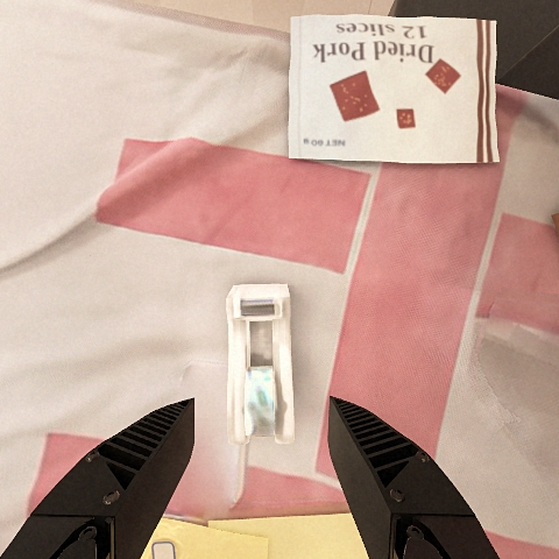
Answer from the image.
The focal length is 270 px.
The width of the white snack packet is 12.3 cm.
A ruler laid along the white snack packet would read about 17.3 cm.
Of the two, the white snack packet and the white tape dispenser, the one nearest the camera is the white tape dispenser.
